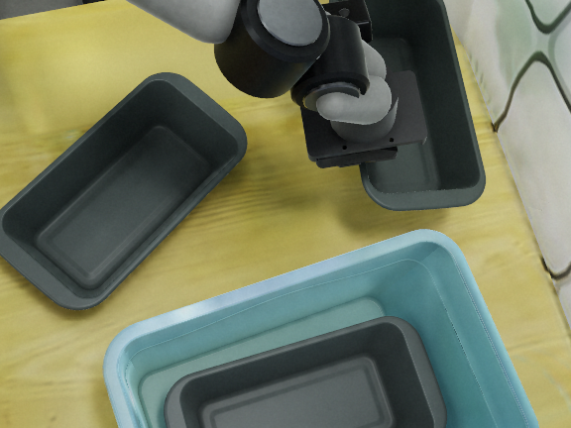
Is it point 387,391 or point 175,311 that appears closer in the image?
point 175,311

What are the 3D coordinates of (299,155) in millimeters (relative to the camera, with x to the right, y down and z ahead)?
(16, -66, 891)

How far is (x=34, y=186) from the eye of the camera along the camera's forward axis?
0.765 meters

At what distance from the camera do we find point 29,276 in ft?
2.413

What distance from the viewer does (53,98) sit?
861mm

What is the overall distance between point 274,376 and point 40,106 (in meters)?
0.375

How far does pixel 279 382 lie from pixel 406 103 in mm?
308

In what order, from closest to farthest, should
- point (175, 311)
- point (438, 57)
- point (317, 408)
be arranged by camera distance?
point (175, 311) → point (317, 408) → point (438, 57)

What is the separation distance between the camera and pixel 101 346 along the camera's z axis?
0.784 meters

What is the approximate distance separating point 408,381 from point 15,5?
1109 mm

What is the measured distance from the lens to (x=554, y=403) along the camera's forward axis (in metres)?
0.846

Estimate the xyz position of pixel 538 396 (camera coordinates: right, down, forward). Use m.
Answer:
(0.270, 0.195, 0.845)

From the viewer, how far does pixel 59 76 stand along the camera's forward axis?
87.1cm

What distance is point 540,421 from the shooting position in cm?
83.6

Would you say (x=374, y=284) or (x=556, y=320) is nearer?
(x=374, y=284)

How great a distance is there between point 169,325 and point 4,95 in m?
0.368

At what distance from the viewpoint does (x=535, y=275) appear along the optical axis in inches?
35.13
